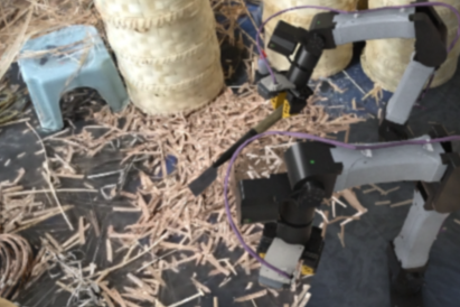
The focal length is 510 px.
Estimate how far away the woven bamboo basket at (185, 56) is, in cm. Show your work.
Actual size ≈ 28.8 cm
Edges: (107, 39), (213, 13)
Size in pixels = √((213 - 107)² + (39 - 13)²) = 109 px
Distance from the camera = focal length × actual size / size in pixels = 510 × 28.8 / 109 = 134.8 cm
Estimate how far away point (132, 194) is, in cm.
130.2
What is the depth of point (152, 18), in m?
1.235
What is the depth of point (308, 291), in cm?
113.6
